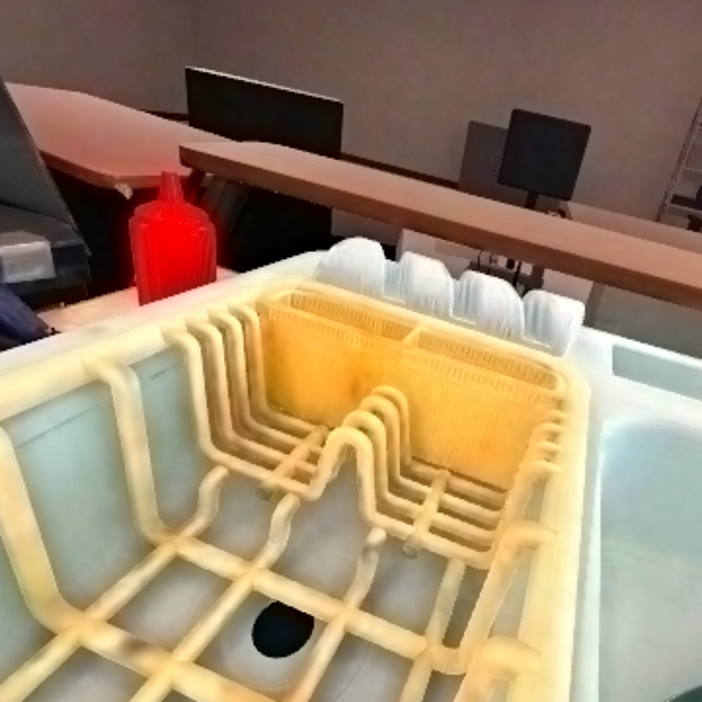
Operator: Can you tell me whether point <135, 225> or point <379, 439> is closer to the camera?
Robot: Point <379, 439>
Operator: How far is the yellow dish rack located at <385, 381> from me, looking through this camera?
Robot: Approx. 15.5cm
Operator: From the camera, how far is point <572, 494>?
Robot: Approx. 8.9cm
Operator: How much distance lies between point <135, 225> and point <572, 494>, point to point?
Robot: Approx. 22.7cm
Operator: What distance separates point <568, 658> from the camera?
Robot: Approx. 6.2cm
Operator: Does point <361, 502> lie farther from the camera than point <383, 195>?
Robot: No
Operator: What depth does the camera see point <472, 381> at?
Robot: Approx. 13.7cm
